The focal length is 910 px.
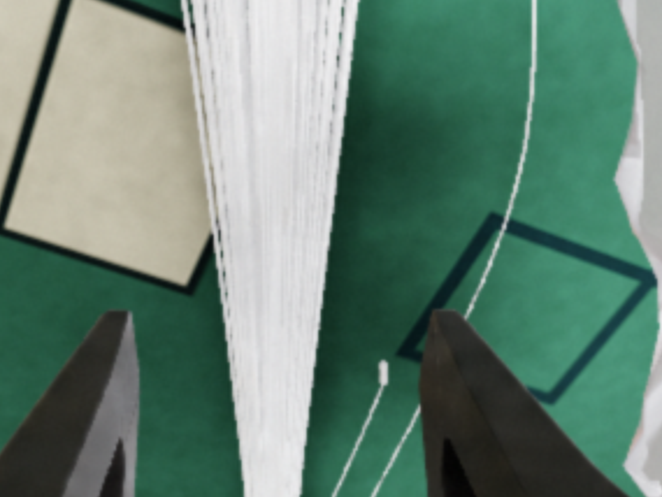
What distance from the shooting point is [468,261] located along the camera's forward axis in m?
0.144

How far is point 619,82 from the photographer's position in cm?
12.8

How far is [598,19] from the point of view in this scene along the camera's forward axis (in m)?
0.123

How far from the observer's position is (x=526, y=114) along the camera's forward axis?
13.0 cm

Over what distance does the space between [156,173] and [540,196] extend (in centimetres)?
5.7

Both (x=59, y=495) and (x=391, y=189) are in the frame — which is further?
(x=391, y=189)

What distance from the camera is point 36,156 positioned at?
0.421 ft

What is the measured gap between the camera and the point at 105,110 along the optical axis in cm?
12.5

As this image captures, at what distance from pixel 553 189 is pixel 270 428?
5.9 centimetres

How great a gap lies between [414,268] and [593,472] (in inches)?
2.67

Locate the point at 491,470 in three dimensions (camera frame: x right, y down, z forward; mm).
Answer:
(15, 20, 85)

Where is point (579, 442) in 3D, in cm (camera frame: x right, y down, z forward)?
(4.5, 3.5, 17.0)

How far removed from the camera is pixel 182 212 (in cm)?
13.6

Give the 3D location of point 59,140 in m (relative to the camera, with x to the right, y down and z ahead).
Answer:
(-0.039, -0.015, 0.127)

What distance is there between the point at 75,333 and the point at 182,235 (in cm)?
2.7

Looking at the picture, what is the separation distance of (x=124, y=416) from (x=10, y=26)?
0.054 m

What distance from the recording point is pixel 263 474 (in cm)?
15.6

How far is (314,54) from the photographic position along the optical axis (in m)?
0.118

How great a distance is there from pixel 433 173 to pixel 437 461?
0.149 feet
